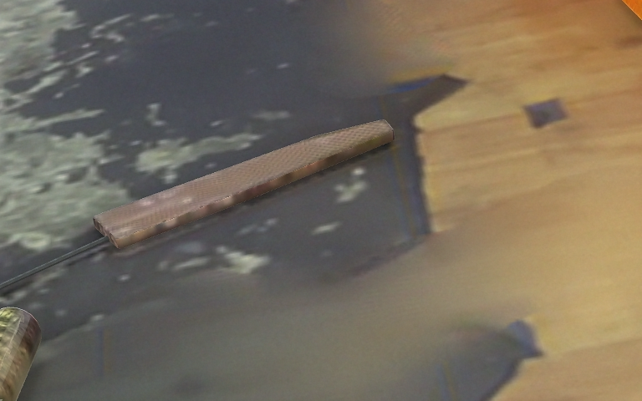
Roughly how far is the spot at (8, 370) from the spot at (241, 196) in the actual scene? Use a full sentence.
The vector from the spot at (8, 370) to the spot at (241, 196) has a length of 85 millimeters.
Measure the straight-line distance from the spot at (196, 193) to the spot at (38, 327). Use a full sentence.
The real-world distance between the spot at (196, 193) and the spot at (38, 327) is approximately 64 millimeters.
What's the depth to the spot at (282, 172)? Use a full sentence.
The distance between the lens and the spot at (282, 172) is 555 millimeters.
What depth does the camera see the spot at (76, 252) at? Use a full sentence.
The camera is separated from the spot at (76, 252) by 542 millimeters.
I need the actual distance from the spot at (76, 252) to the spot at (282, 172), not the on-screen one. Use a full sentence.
The real-world distance between the spot at (76, 252) and the spot at (282, 172) is approximately 51 millimeters.
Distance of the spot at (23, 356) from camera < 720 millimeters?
Yes.
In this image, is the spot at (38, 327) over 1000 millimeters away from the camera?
No.
